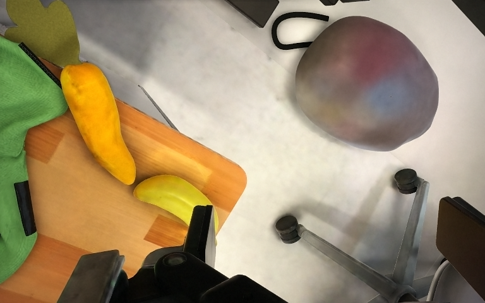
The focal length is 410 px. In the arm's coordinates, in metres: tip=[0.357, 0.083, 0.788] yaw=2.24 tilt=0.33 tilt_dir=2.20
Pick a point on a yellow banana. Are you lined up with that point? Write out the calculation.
Yellow banana: pixel (173, 196)
Going straight down, the gripper lands at: (136, 61)
Gap right in the image ≈ -0.032 m (measured parallel to the ground, though from here the point appears right of the landing spot)
Gap up in the image ≈ -0.069 m
Image right, in the arm's axes = (cos(yaw), sin(yaw)) = (cos(2.24), sin(2.24)) = (-0.620, 0.784)
Image up, in the arm's axes = (-sin(yaw), cos(yaw)) = (-0.784, -0.620)
Move = gap right × image right + gap up × image up = -0.032 × (-0.620, 0.784) + (-0.069) × (-0.784, -0.620) = (0.074, 0.018) m
Goal = tip + move = (0.357, 0.083) + (0.074, 0.018) = (0.431, 0.101) m
Distance to move = √(0.074² + 0.018²) = 0.076 m
Lined up (within 0.02 m)? 0.076 ≥ 0.02, so no
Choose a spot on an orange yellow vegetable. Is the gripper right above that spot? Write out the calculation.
Orange yellow vegetable: pixel (95, 114)
Going straight down, the gripper lands at: (136, 61)
Gap right in the image ≈ -0.087 m
Gap up in the image ≈ 0.010 m (measured parallel to the ground, though from here the point appears below the landing spot)
Image right, in the arm's axes = (cos(yaw), sin(yaw)) = (cos(2.24), sin(2.24)) = (-0.620, 0.784)
Image up, in the arm's axes = (-sin(yaw), cos(yaw)) = (-0.784, -0.620)
Move = gap right × image right + gap up × image up = -0.087 × (-0.620, 0.784) + 0.010 × (-0.784, -0.620) = (0.046, -0.074) m
Goal = tip + move = (0.357, 0.083) + (0.046, -0.074) = (0.403, 0.009) m
Distance to move = √(0.046² + (-0.074)²) = 0.087 m
Lined up (within 0.02 m)? 0.087 ≥ 0.02, so no
